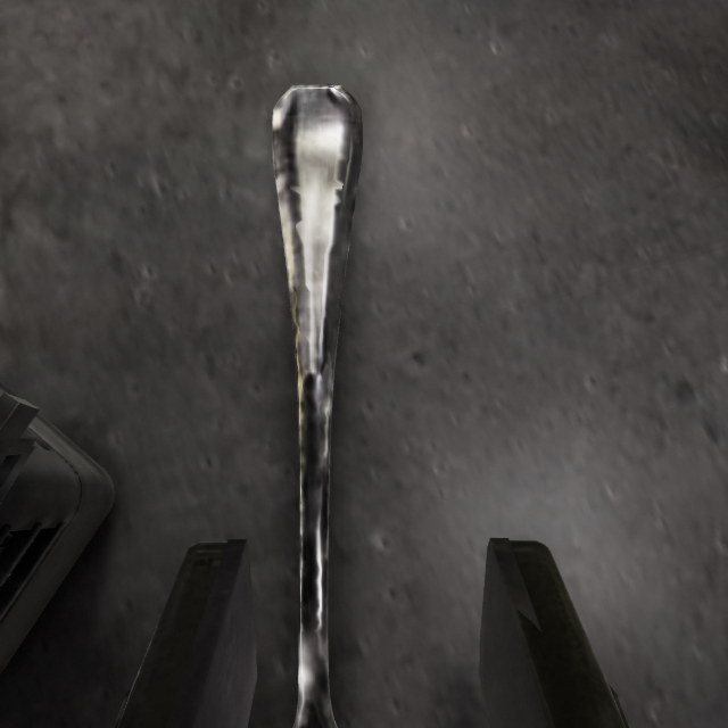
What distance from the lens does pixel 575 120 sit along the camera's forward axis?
0.466 ft

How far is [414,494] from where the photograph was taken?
126 millimetres

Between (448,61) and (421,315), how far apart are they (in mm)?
61

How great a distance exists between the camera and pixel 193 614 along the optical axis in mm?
65

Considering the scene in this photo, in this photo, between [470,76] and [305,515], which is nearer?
[305,515]

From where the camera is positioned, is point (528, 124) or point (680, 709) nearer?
point (680, 709)

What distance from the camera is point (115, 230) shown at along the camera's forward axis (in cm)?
13.6

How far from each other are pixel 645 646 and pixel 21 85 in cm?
18.0

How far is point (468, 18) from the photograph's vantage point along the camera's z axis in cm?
14.7

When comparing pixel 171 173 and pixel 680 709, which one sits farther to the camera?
pixel 171 173

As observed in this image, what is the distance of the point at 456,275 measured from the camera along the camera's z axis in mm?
135

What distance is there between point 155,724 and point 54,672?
0.083 metres

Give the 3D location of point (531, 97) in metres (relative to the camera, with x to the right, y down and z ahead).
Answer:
(0.038, -0.061, 0.143)

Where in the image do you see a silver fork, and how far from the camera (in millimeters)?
(333, 131), 138 millimeters

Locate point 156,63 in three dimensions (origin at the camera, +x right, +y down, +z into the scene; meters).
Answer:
(-0.048, -0.070, 0.144)

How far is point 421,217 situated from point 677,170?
59 millimetres

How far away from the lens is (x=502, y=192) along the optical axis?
0.454 feet

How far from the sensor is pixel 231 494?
0.126 meters
